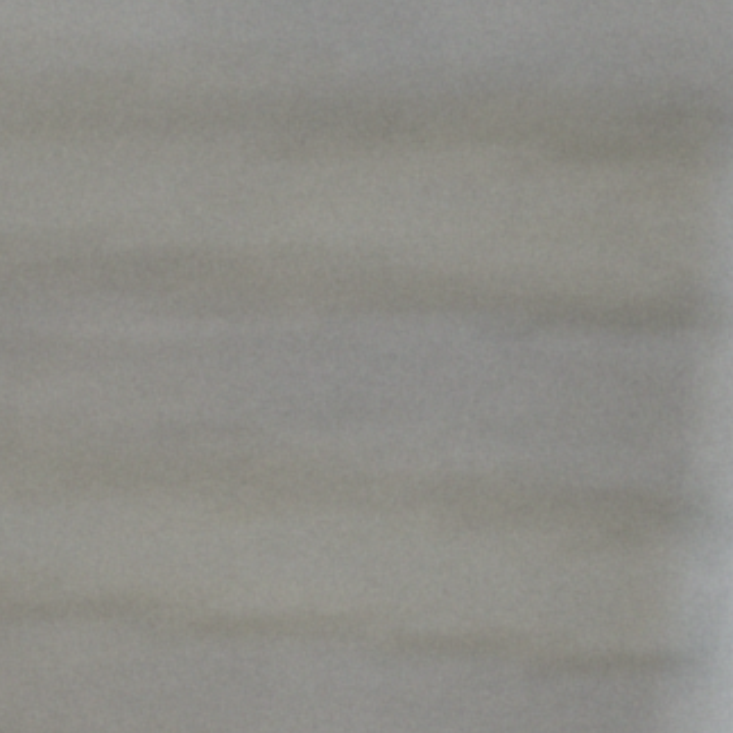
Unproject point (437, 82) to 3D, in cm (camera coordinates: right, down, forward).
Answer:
(0.3, -1.2, 7.7)

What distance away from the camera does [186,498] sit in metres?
0.082

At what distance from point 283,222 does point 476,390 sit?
0.036 feet

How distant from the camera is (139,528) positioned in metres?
0.083

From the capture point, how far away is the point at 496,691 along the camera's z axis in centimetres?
8.2

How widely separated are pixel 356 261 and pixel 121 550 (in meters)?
0.018

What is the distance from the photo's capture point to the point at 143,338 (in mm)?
80

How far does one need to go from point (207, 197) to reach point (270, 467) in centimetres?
1.2

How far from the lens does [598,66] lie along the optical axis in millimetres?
76

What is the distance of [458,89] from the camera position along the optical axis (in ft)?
0.252

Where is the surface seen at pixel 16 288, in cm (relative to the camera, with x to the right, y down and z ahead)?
(-1.6, -0.4, 8.0)

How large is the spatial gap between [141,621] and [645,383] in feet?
0.084

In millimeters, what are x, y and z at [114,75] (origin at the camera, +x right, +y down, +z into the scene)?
(-11, -13, 78)

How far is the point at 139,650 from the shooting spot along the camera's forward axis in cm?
8.3

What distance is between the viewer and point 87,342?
8.1cm

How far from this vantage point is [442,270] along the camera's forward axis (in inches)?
3.07
